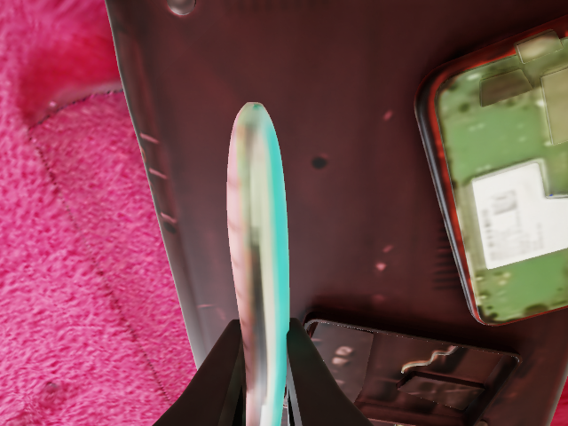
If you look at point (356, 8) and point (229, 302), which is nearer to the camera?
point (356, 8)

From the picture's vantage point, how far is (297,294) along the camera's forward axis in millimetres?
180

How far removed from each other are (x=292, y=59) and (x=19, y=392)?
23.7 centimetres

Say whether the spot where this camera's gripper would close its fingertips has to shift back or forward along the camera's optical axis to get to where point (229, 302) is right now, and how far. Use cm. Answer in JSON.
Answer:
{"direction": "forward", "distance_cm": 7.1}

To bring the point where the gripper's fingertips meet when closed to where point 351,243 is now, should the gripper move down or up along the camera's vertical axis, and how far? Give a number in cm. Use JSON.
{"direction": "up", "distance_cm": 1.9}

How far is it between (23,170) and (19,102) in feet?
0.093

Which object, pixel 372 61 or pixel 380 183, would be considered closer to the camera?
pixel 372 61

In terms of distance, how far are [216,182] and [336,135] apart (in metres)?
0.044

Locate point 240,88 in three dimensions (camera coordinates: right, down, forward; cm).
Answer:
(-1.4, -3.8, 13.7)

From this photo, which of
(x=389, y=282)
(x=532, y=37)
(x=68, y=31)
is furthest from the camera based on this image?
(x=389, y=282)

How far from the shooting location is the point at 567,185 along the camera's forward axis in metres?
0.147

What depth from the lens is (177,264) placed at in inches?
6.90

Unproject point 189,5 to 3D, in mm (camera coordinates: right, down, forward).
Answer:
(-26, -58, 125)

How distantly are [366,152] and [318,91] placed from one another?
1.04 inches

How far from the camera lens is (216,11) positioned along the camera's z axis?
126 mm

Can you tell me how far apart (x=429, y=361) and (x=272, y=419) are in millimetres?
112

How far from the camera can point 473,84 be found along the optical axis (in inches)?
5.11

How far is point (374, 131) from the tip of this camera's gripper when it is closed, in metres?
0.075

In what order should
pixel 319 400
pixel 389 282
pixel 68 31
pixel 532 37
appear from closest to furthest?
pixel 319 400 → pixel 532 37 → pixel 68 31 → pixel 389 282

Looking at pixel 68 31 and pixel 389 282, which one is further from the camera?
pixel 389 282

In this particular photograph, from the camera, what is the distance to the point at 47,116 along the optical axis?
167 mm

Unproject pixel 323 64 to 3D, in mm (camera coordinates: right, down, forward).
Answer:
(12, -45, 134)

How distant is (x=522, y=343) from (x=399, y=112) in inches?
4.92

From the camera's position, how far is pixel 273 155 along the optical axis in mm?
76

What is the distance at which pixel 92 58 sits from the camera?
0.157m

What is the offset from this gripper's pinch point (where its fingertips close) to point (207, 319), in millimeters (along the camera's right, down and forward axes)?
(-27, 14, 76)

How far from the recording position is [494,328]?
192 millimetres
